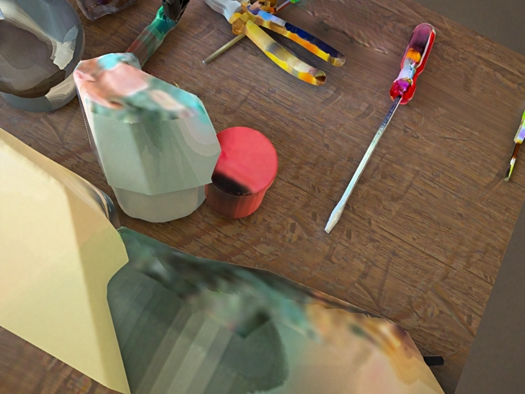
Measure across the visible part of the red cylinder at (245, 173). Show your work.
Actual span ≈ 5.3 cm
Opposite edges: (214, 167), (273, 180)
Span in pixels = sqrt((273 - 214)^2 + (180 - 167)^2) = 60 px
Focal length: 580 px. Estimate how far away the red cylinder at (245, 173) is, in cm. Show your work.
Distance from the camera = focal length * actual span / span in pixels = 580 * 5.3 / 60 = 51.2 cm
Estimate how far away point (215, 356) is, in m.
0.407
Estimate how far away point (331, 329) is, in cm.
47.9
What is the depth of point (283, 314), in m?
0.470
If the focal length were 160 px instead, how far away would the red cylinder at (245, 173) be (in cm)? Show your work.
Distance from the camera = focal length * actual span / span in pixels = 160 * 5.3 / 60 = 14.1 cm
